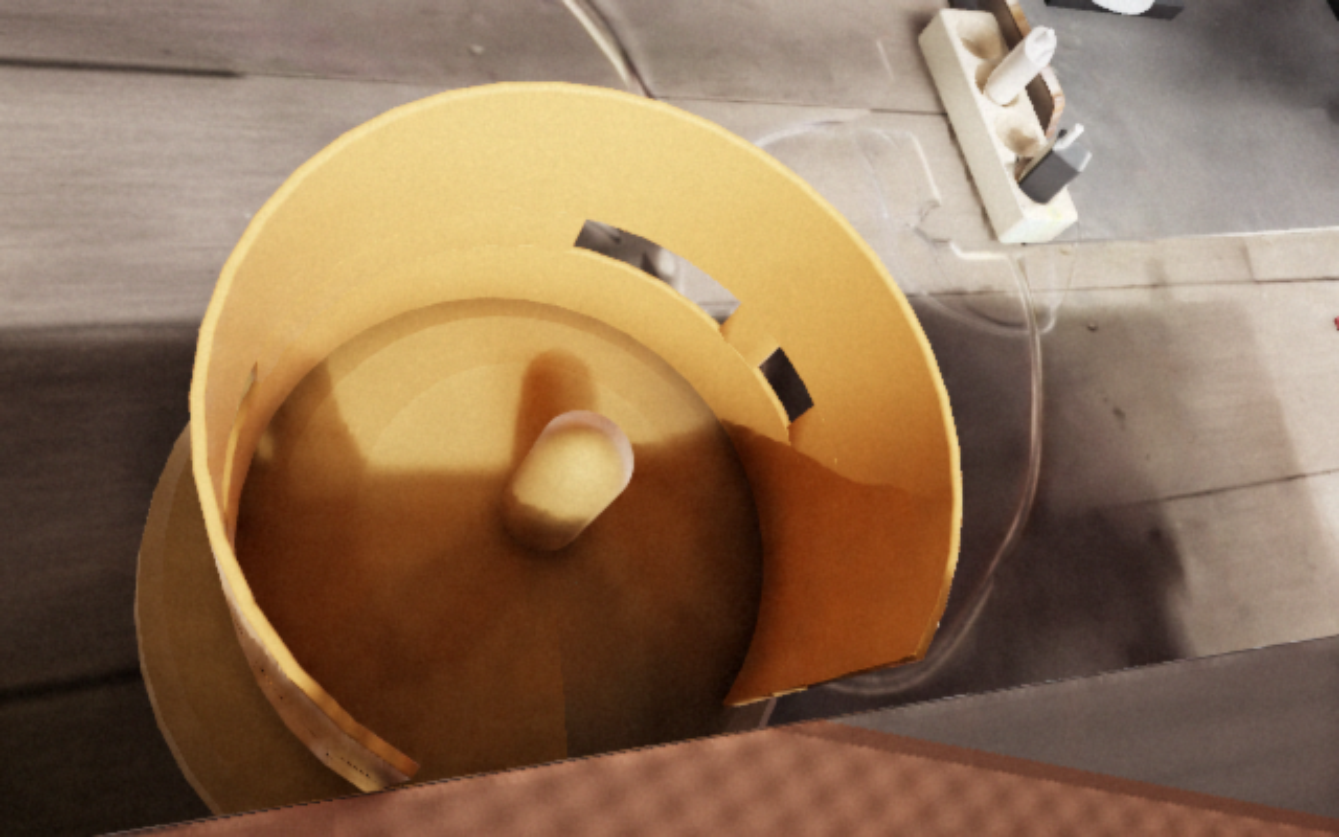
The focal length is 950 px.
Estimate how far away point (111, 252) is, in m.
0.514
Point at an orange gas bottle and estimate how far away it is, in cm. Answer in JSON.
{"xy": [524, 555], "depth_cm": 30.4}
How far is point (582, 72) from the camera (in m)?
0.677
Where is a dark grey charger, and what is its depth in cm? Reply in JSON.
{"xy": [1074, 153], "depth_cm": 70.5}
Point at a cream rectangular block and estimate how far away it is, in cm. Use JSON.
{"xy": [963, 34], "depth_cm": 80.3}
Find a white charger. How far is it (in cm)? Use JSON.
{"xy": [1042, 40], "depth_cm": 72.2}
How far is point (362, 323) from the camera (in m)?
0.336
